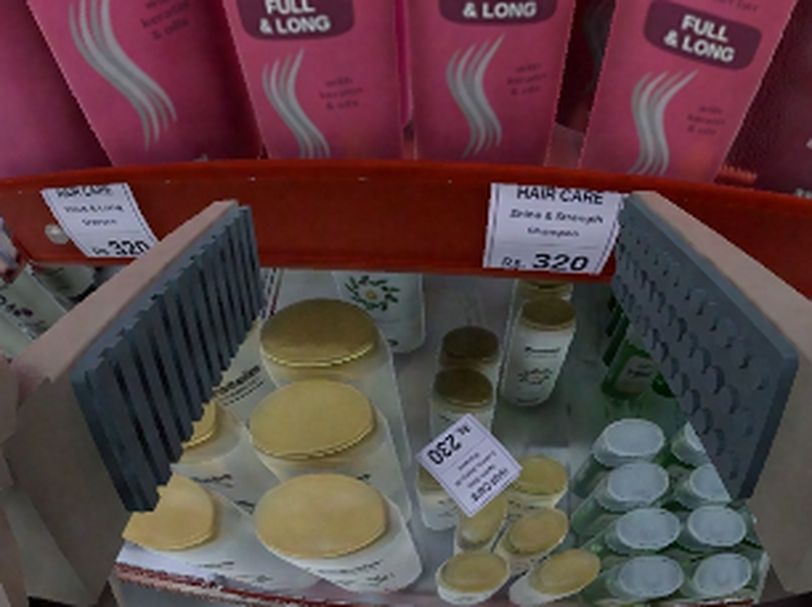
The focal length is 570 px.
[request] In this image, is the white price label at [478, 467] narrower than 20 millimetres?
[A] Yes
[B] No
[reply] [B] No
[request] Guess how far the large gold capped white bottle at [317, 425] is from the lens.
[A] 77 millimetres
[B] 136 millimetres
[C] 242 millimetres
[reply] [C] 242 millimetres
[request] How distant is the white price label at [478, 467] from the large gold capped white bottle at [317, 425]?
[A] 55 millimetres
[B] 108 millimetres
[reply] [B] 108 millimetres
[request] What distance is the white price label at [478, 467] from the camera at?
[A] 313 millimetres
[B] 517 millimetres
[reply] [A] 313 millimetres
